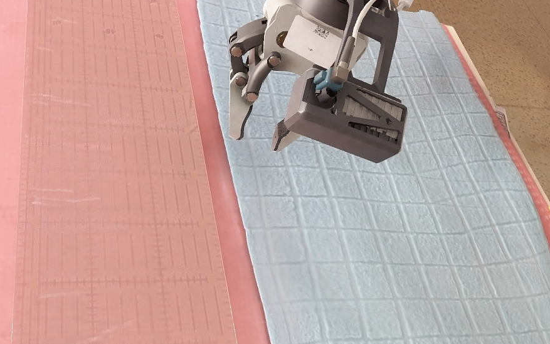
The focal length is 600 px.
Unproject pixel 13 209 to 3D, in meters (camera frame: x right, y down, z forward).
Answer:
(-0.192, 0.028, 0.435)

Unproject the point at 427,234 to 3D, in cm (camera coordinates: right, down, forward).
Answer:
(14.2, 5.8, 56.1)

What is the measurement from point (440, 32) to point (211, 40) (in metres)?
0.338

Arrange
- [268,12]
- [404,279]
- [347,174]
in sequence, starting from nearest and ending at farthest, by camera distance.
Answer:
1. [268,12]
2. [404,279]
3. [347,174]

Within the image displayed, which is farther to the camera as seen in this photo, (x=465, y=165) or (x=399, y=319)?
(x=465, y=165)

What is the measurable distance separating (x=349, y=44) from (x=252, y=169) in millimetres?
227

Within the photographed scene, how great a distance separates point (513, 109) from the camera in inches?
86.32

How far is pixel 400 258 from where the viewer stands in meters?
0.531

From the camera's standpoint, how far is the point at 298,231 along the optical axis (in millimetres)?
509

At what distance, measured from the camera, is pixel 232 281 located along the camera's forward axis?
463mm

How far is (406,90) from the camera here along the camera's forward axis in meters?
0.690

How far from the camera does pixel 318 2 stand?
1.284 feet

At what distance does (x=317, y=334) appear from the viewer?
0.455 meters

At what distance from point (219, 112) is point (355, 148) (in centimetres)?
23.6

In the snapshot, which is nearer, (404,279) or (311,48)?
(311,48)

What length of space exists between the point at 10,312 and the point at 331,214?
10.71 inches

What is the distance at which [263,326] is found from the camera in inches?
17.66
